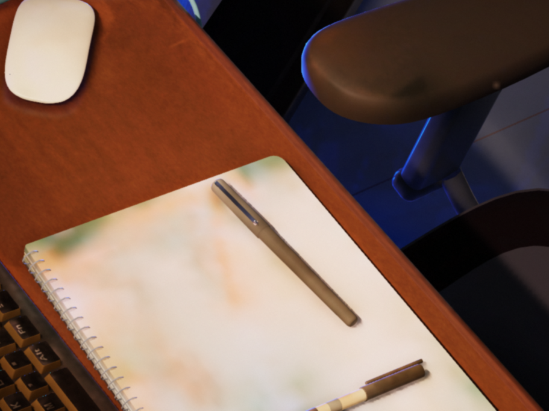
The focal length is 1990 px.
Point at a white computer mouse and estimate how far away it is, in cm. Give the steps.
Position in the image: (56, 75)
Edge pixels: (9, 40), (87, 56)
Span in pixels = sqrt((87 - 9)^2 + (56 - 40)^2) = 80 px
Physical span: about 5.9 cm
Distance from the camera = focal length * physical span / span in pixels = 1990 * 5.9 / 80 = 146.8 cm
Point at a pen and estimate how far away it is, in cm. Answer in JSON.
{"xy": [395, 378], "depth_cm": 129.7}
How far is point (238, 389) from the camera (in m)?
1.28
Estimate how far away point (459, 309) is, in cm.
175.0
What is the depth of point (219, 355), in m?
1.30
